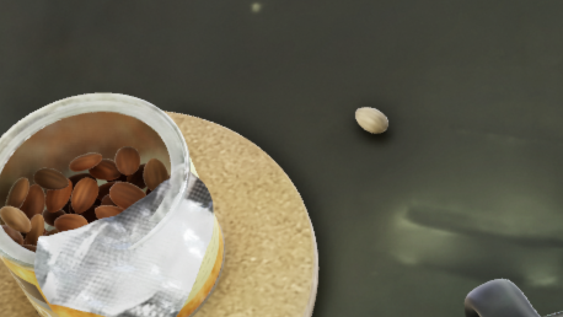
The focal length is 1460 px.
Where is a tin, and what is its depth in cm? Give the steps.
Location: (143, 231)
Opposite edges: (7, 266), (198, 177)
Apparent size = sqrt((198 - 7)^2 + (266 - 177)^2) = 211 px
Real size: about 7.9 cm
Depth = focal length * real size / apparent size = 1460 * 7.9 / 211 = 54.7 cm
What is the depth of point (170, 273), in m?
0.54
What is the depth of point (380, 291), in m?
0.61
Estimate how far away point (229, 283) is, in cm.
60.8
